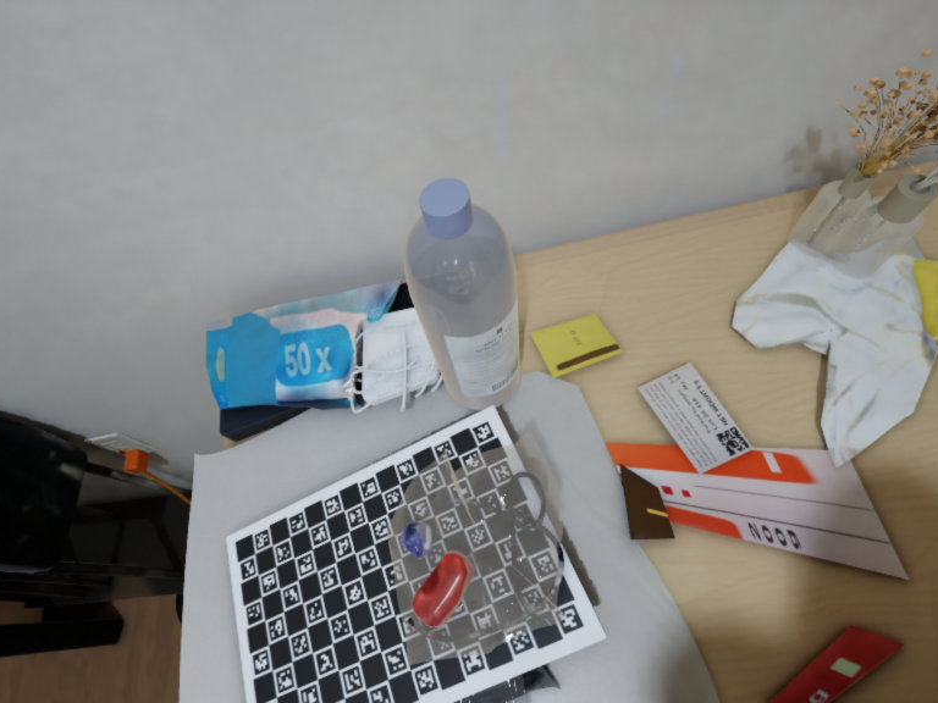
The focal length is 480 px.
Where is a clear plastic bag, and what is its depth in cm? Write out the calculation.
Location: (451, 609)
Endpoints: (392, 561), (562, 533)
Apparent span = √((562 − 392)² + (561 − 533)²) = 172 px
Real span ≈ 14.4 cm
Distance = focal length × real span / apparent span = 480 × 14.4 / 172 = 40.2 cm
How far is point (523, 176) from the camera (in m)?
0.48
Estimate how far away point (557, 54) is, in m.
0.38
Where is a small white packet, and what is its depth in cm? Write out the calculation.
Location: (687, 391)
Endpoints: (671, 435), (719, 401)
Apparent span = √((719 − 671)² + (435 − 401)²) = 59 px
Real span ≈ 5.7 cm
Distance = focal length × real span / apparent span = 480 × 5.7 / 59 = 46.4 cm
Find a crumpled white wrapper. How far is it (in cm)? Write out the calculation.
Location: (887, 326)
Endpoints: (798, 250), (914, 407)
Apparent span = √((914 − 798)² + (407 − 250)²) = 195 px
Real span ≈ 18.2 cm
Distance = focal length × real span / apparent span = 480 × 18.2 / 195 = 44.8 cm
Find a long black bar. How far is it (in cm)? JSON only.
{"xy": [60, 637], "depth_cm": 105.7}
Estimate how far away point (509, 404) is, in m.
0.50
